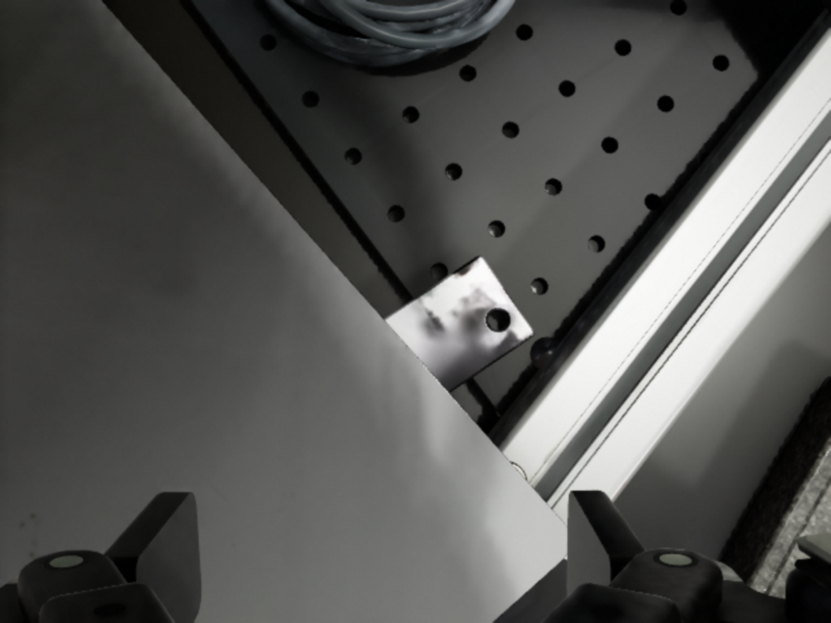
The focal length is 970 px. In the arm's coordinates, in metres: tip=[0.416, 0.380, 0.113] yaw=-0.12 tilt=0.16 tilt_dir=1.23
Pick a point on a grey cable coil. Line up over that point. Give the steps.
Grey cable coil: pixel (394, 44)
Going straight down, the gripper lands at: (382, 469)
Error right in the picture ≈ 0.004 m
Error up in the picture ≈ 0.137 m
Picture right, in the arm's axes = (cos(yaw), sin(yaw)) = (cos(-0.12), sin(-0.12)) = (0.993, -0.120)
Picture up, in the arm's axes = (-sin(yaw), cos(yaw)) = (0.120, 0.993)
Move = error right * picture right + error up * picture up = 0.004 * (0.993, -0.120) + 0.137 * (0.120, 0.993) = (0.020, 0.136) m
Goal = tip + move = (0.416, 0.380) + (0.020, 0.136) = (0.436, 0.516) m
Distance to move = sqrt(0.020^2 + 0.136^2) = 0.137 m
Lined up to begin with (within 0.02 m)? 0.137 >= 0.02, so no
